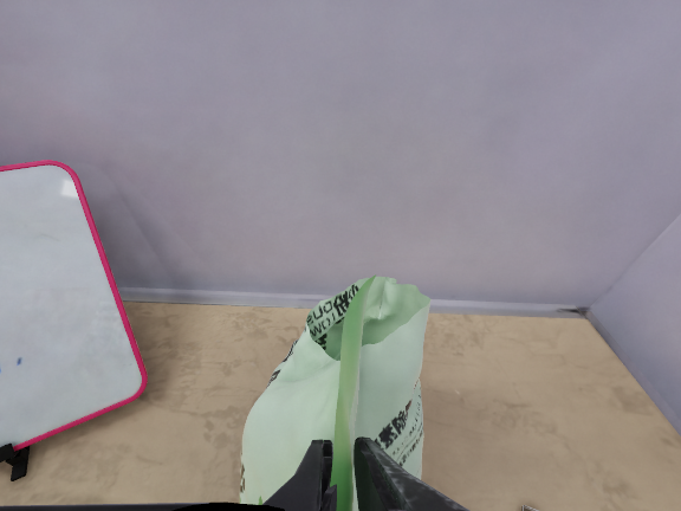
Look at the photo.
- point column 595, row 318 vs point column 598, row 357 depth delta: 92 mm
- point column 438, row 461 camera depth: 389 mm
- point column 255, row 420 depth from viewpoint: 175 mm
- farther of point column 38, row 23 and point column 312, row 355: point column 38, row 23
- point column 99, row 8 distance from lens: 300 mm
- direct distance point column 38, row 23–point column 598, row 357: 858 mm
- range point column 595, row 318 to point column 438, row 461: 452 mm
